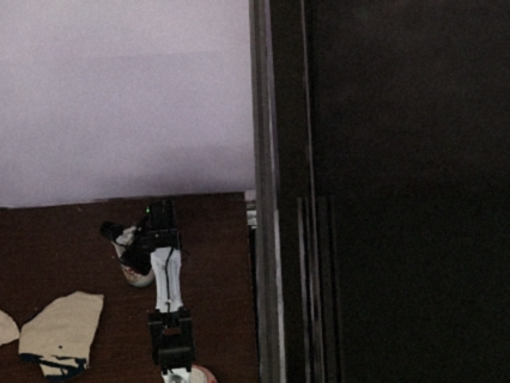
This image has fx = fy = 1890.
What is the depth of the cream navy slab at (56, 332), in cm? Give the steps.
Physical size ≈ 17.0 cm
Endpoints: (24, 325), (92, 341)
Size in the image = √((92 - 24)² + (341 - 325)²) = 70 px
Distance = focal length × physical size / size in the image = 1890 × 17.0 / 70 = 459.0 cm
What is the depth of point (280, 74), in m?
5.714
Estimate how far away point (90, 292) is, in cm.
447.2
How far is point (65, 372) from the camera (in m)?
4.350
